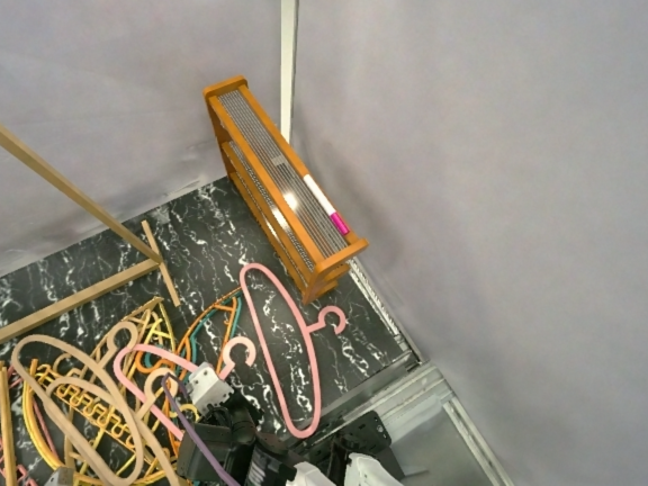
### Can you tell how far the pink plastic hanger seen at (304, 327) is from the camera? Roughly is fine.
69 cm

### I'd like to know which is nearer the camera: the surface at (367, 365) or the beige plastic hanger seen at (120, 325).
the beige plastic hanger seen at (120, 325)

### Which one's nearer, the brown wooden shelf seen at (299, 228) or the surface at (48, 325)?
the brown wooden shelf seen at (299, 228)

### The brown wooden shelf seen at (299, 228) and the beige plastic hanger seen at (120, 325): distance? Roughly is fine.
47 cm

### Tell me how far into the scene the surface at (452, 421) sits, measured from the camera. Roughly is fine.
69 cm

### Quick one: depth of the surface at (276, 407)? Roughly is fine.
63 cm

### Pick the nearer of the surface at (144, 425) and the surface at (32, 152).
the surface at (32, 152)

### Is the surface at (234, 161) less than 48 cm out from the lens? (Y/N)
N

